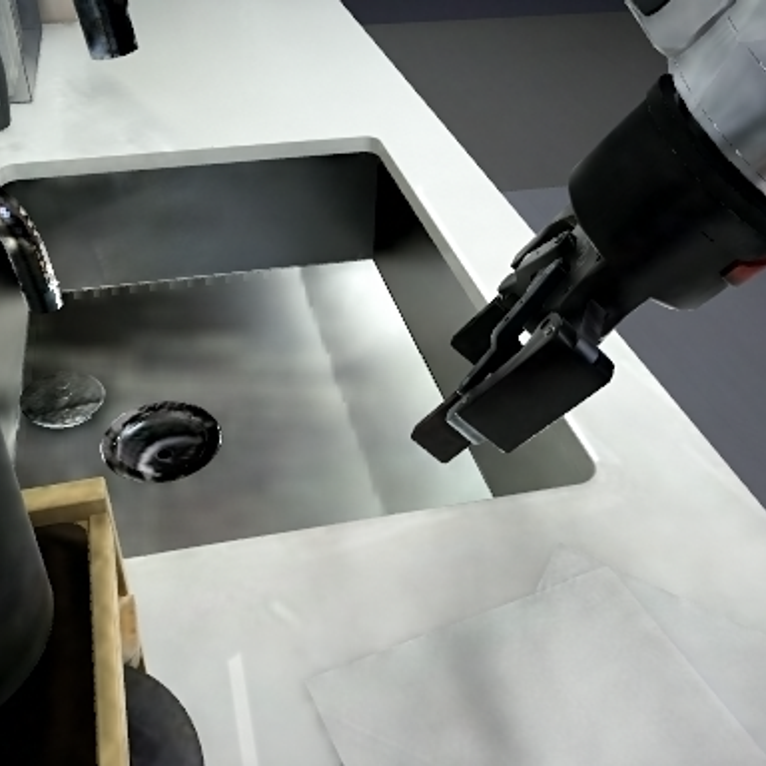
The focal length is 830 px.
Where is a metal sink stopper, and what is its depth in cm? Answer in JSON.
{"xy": [46, 397], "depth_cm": 81.9}
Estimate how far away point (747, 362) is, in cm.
205.8
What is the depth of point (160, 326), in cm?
93.9
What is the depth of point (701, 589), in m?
0.46
